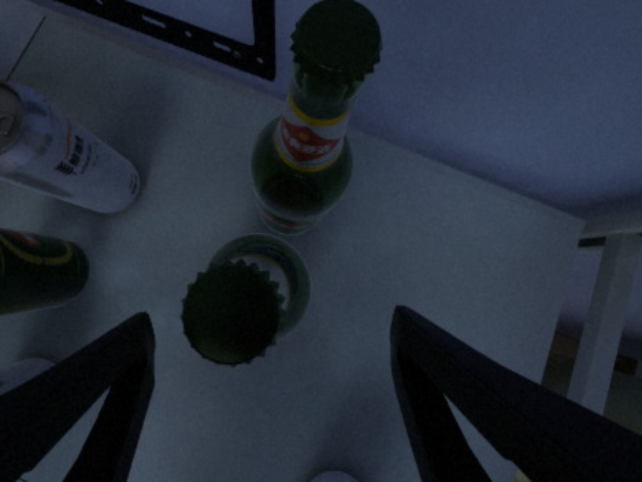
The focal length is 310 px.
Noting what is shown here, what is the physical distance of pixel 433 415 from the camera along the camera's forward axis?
0.088m

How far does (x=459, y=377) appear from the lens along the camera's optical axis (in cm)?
6.8

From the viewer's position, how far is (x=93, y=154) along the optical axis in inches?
8.90

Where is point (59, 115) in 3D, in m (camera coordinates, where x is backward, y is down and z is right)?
(-0.188, -0.091, -0.190)

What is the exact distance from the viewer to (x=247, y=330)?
8.3 cm

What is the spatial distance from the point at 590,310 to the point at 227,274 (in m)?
0.427

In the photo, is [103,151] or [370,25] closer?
[370,25]

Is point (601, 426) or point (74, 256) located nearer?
point (601, 426)

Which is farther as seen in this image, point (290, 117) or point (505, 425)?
point (290, 117)

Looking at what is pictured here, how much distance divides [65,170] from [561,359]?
1414mm

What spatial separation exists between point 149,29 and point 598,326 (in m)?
0.605

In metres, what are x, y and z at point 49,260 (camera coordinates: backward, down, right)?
(-0.243, 0.017, -0.247)

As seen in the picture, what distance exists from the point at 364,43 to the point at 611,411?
3.701 ft

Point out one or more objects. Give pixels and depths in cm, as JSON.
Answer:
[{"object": "green beer bottle", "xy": [23, 266], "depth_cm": 21.3}, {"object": "white can", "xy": [67, 158], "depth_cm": 19.8}, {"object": "rack", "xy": [602, 233], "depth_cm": 39.6}]

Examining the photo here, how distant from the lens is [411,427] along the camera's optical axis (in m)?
0.089

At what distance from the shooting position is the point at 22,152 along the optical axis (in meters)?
0.167

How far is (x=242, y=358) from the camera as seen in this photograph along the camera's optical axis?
8.3 centimetres

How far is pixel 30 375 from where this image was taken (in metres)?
0.254
